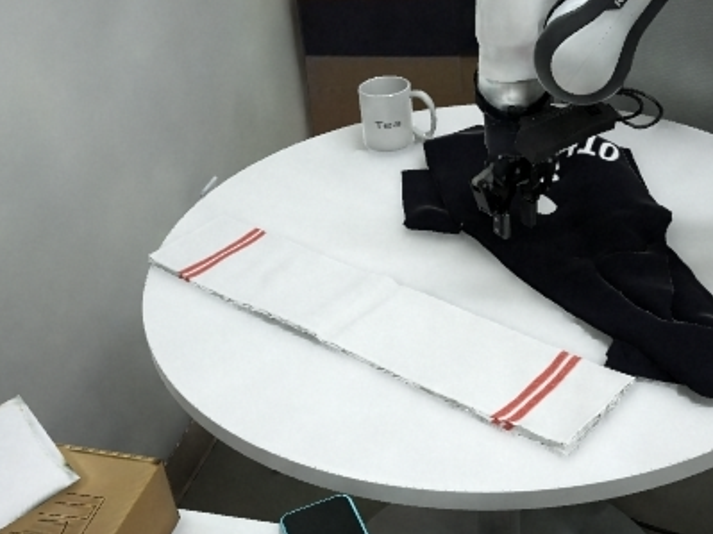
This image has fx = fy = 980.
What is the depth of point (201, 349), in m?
1.16
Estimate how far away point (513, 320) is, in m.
1.15
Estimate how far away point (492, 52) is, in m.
1.11
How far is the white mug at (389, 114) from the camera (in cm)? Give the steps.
Real span ≈ 11.7 cm
Endpoints: (361, 114), (436, 114)
Span in pixels = 436 − 361 = 75 px
Depth = focal length × real span / span in pixels = 980 × 11.7 / 75 = 152.9 cm
